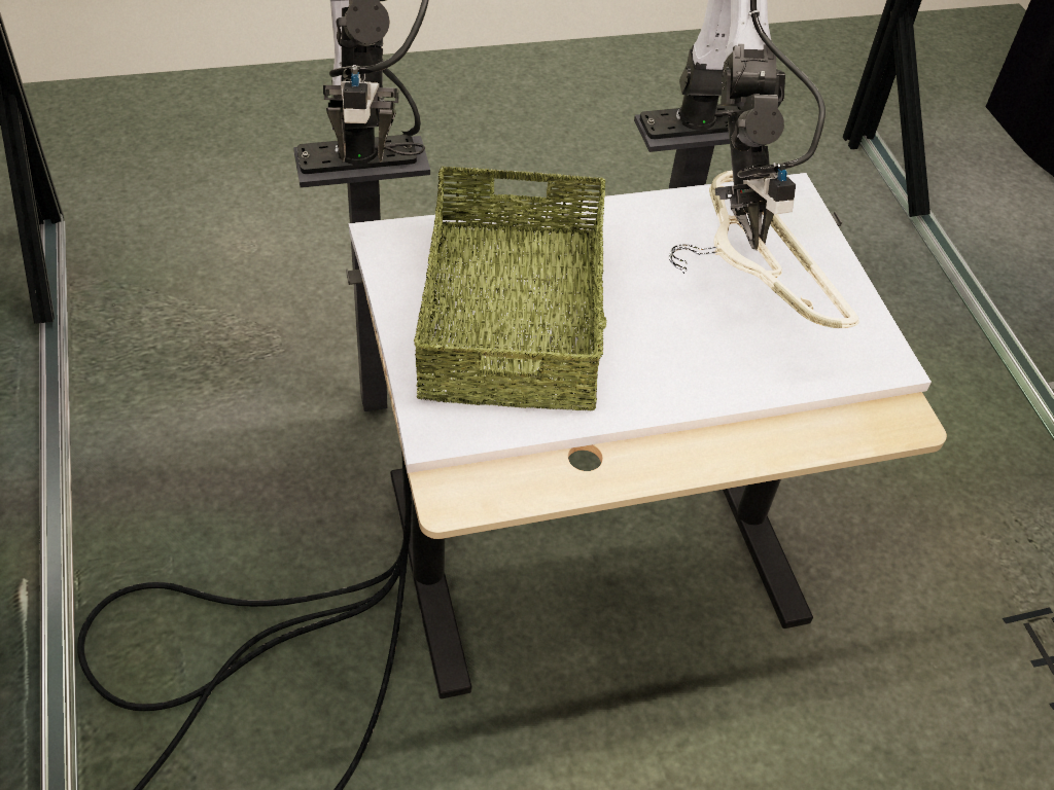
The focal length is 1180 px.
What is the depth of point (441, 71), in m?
3.363
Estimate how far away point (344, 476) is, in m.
2.402
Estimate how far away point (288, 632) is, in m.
2.163
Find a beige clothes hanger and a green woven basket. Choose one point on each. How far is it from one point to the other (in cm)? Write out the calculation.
Beige clothes hanger: at (823, 279), depth ~ 175.0 cm
Green woven basket: at (488, 244), depth ~ 190.8 cm
Offset across the image ~ 50.9 cm
Depth offset = 190.8 - 175.0 = 15.8 cm
Total distance = sqrt(offset across the image**2 + depth offset**2) = sqrt(50.9**2 + 15.8**2) = 53.3 cm
